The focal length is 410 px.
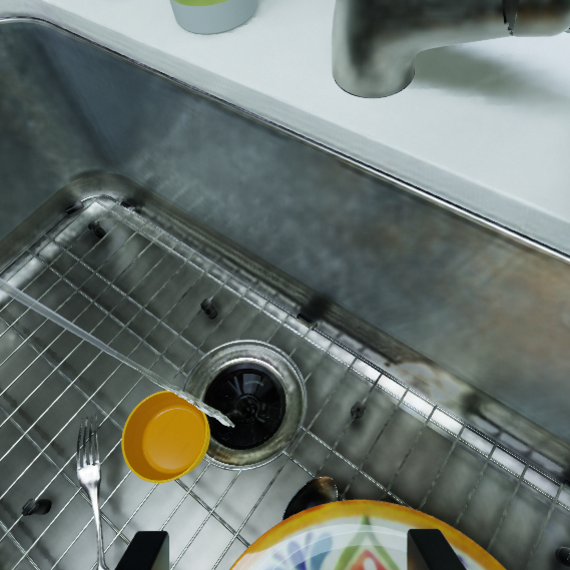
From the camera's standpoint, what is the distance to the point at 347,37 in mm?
227

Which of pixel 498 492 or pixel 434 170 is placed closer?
pixel 434 170

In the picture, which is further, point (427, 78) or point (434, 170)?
point (427, 78)

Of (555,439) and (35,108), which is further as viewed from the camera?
(35,108)

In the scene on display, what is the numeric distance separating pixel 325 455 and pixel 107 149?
0.410 m

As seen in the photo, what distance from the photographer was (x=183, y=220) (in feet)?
1.603

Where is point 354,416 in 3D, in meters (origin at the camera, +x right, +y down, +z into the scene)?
(0.062, 0.117, 0.371)

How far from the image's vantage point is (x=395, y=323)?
0.363 m

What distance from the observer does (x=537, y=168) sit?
210mm

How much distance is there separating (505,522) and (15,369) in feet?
1.629

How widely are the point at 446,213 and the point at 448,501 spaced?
25.9cm

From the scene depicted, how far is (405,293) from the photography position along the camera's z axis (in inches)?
12.55

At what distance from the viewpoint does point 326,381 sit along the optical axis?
41.2 centimetres

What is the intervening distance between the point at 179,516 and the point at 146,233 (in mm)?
302

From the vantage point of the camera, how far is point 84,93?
0.412 metres

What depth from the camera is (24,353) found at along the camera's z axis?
0.454 metres

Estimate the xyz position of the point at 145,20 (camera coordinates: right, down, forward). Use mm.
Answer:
(-103, -196, 305)
